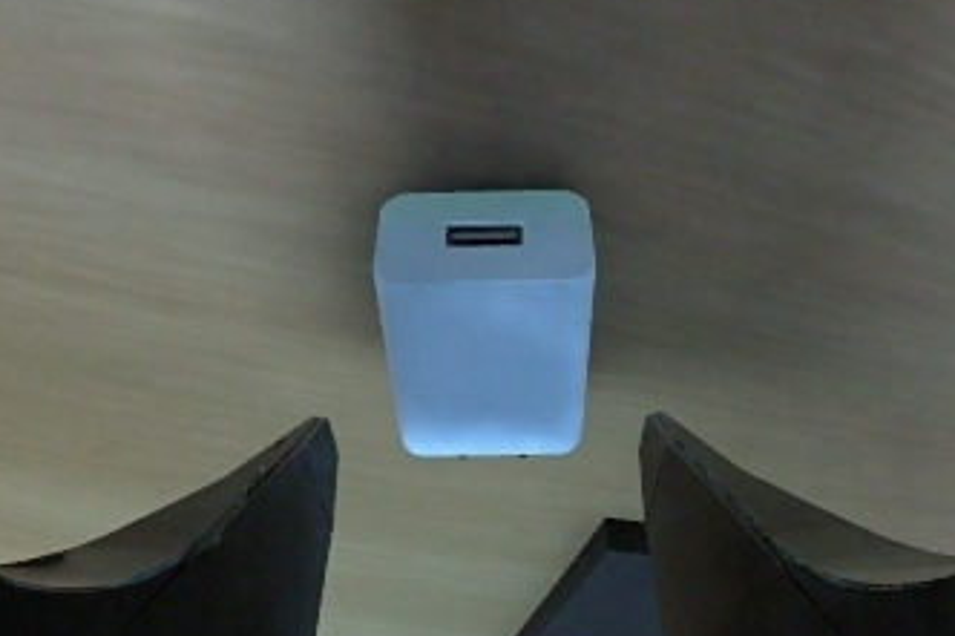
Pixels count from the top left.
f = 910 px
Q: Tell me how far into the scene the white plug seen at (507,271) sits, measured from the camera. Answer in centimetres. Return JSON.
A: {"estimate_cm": 14.4}
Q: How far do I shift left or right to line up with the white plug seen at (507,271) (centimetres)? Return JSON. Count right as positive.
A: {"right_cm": 0.4}
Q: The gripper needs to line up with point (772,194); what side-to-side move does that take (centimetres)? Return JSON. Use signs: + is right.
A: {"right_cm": 5.2}
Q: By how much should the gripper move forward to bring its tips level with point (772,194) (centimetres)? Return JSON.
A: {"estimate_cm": 3.8}
